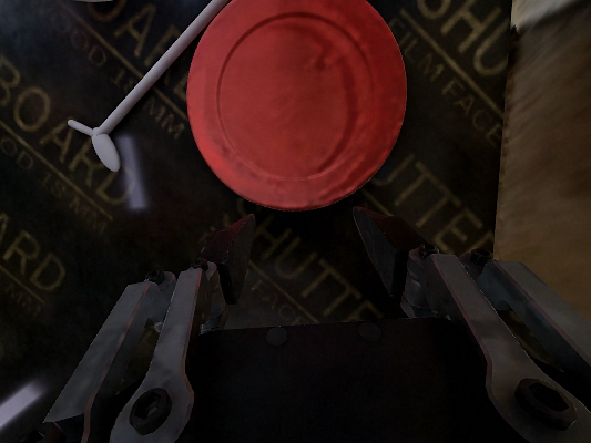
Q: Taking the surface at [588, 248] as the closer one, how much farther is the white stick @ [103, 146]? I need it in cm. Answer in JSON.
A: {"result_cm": 3.3}
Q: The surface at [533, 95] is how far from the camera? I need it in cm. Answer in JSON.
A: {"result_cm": 13.6}
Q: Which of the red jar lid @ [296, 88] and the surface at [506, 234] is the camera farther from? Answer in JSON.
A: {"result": "surface at [506, 234]"}
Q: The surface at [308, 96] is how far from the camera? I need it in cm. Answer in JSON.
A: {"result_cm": 13.2}
